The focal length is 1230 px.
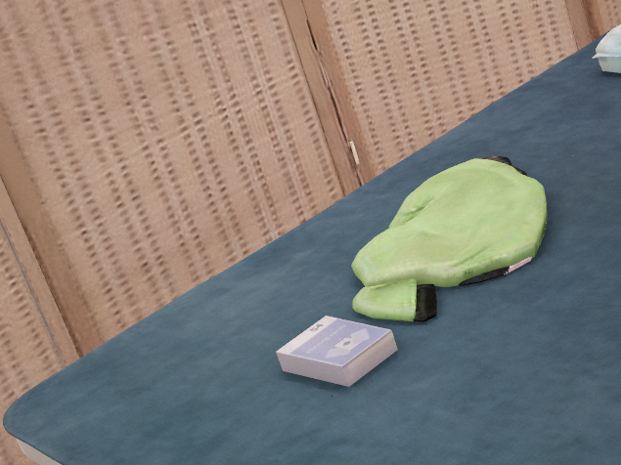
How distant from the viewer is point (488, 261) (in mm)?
990

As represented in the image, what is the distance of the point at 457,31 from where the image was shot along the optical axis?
1.91 metres

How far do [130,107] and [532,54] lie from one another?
694mm

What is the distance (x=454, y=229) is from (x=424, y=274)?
6.2cm

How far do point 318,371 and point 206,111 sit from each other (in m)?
0.87

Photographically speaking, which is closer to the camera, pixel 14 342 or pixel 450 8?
pixel 14 342

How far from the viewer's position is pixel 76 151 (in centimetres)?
165.2

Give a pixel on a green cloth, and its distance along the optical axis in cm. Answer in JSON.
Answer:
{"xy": [472, 204], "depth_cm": 107.7}

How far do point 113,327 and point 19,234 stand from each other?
19.6cm

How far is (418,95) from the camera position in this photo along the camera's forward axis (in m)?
1.90

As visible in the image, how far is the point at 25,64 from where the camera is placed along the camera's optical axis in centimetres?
159.8

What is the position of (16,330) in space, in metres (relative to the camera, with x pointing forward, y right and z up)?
(1.661, -0.397, -0.132)

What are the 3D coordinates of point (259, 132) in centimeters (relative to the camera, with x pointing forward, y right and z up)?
(177.3, -7.3, 14.4)

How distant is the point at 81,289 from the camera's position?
169.2 cm

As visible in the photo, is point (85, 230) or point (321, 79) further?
point (321, 79)

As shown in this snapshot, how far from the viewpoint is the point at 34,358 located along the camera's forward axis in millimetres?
1681

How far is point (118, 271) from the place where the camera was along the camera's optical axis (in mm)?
1713

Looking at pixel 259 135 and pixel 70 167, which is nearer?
pixel 70 167
